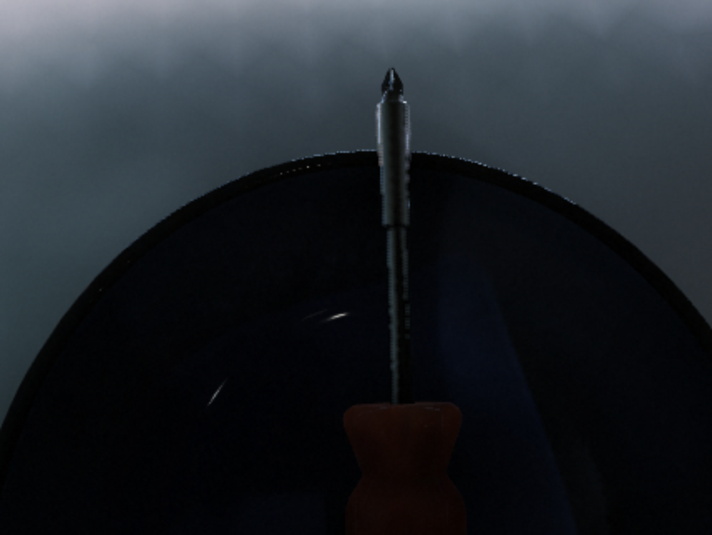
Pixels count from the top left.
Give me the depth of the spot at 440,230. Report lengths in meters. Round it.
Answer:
About 0.21 m from the camera.
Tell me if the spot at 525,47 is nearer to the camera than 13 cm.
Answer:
No
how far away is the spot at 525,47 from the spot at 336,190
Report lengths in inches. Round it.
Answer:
5 in
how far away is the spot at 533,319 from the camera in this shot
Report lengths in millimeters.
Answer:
Roughly 215 mm.
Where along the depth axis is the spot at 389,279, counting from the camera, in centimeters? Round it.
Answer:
The depth is 19 cm.
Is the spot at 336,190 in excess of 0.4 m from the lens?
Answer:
No
